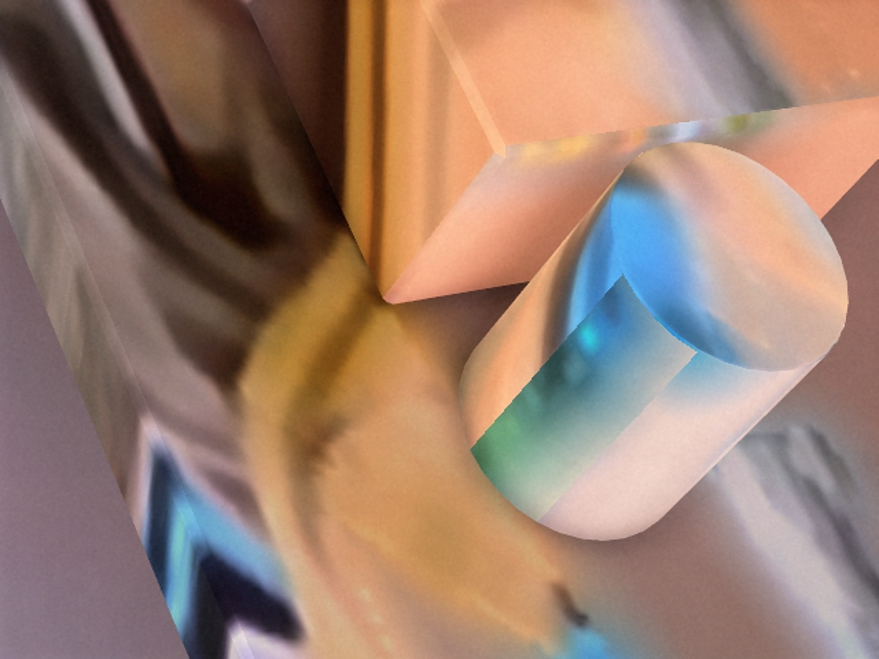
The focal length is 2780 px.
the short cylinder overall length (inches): 4
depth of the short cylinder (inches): 25
